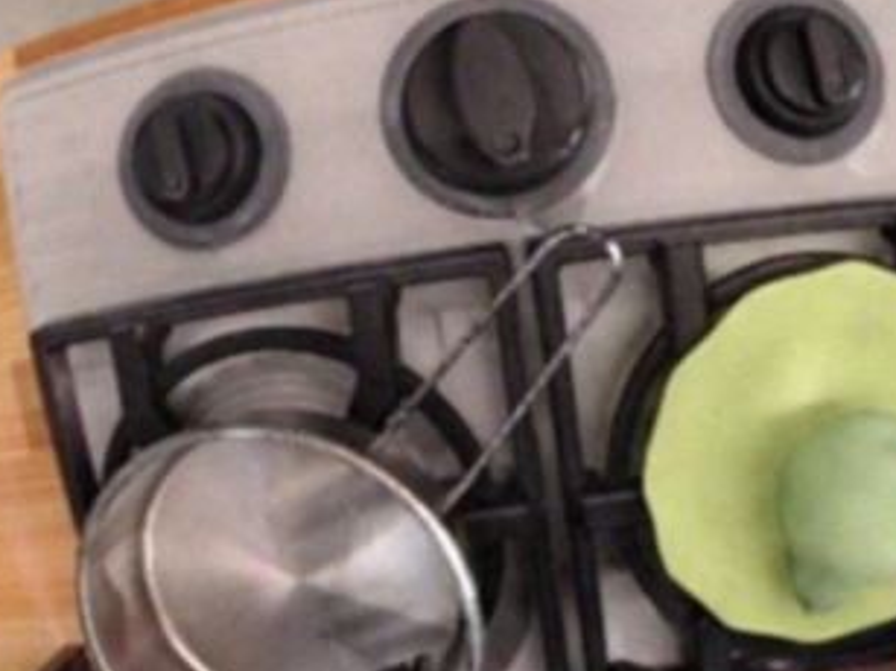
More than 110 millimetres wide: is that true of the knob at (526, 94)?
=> no
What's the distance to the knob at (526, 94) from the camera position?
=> The knob at (526, 94) sits about 176 millimetres away.
